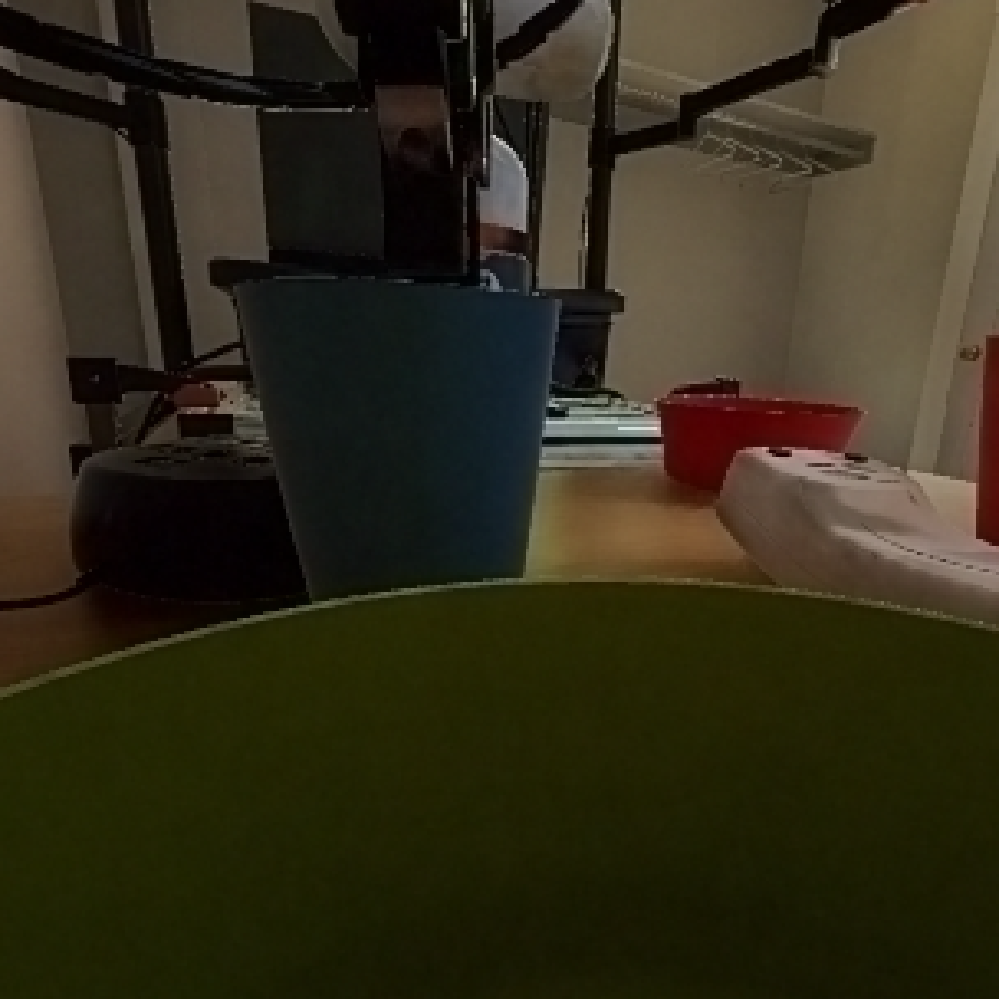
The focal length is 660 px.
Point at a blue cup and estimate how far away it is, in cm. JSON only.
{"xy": [435, 392], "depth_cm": 13.4}
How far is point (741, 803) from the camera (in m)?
0.079
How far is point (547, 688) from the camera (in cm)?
7.7
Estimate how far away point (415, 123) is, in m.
0.156
